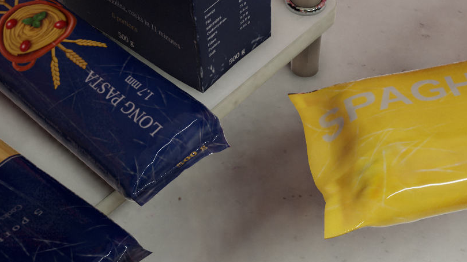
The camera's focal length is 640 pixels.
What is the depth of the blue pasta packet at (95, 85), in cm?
38.3
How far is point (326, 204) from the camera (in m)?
0.299
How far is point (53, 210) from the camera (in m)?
0.338
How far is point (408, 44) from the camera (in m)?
0.548
